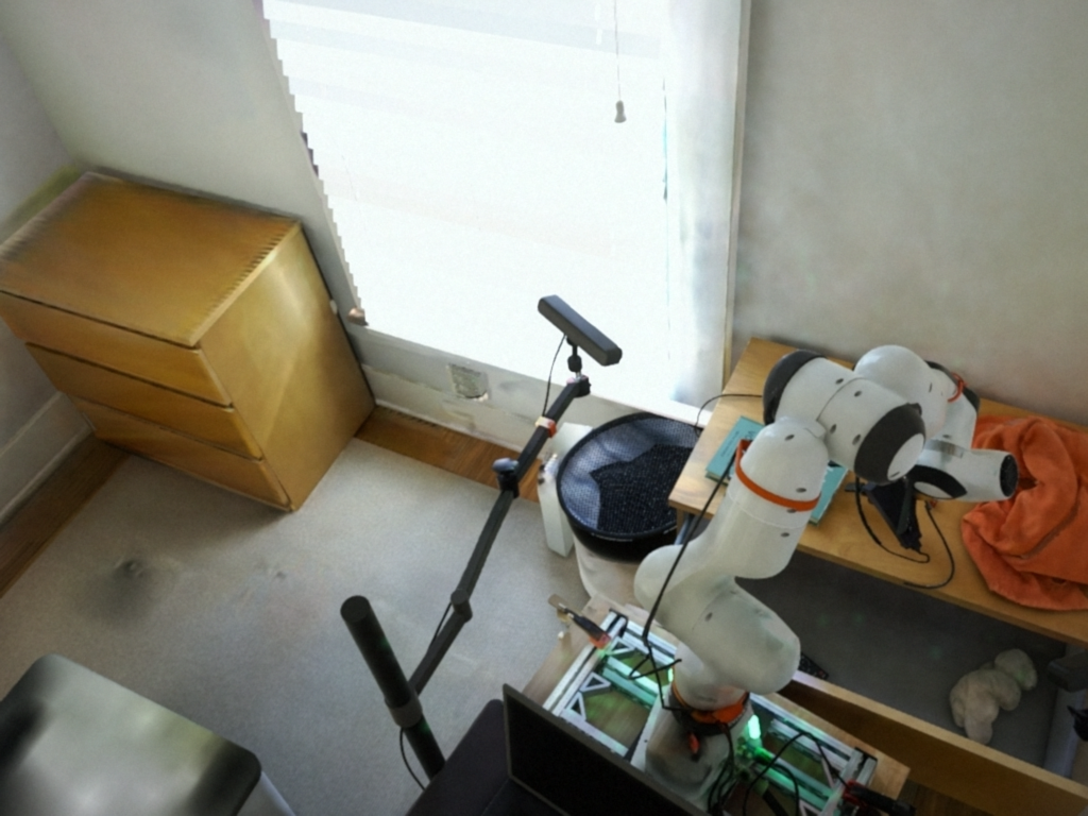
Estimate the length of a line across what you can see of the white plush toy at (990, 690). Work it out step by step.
Real span ≈ 17.9 cm
Opposite edges: (960, 726), (1023, 652)
Apparent span = √((1023 - 960)² + (726 - 652)²) = 97 px
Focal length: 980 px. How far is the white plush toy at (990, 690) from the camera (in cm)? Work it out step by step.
Depth = focal length · real span / apparent span = 980 · 17.9 / 97 = 180.8 cm
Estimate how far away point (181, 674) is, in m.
2.622
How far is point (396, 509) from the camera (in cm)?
290.0
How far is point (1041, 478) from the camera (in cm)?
171.5
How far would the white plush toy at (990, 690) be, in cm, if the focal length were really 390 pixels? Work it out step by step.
Depth = focal length · real span / apparent span = 390 · 17.9 / 97 = 72.0 cm
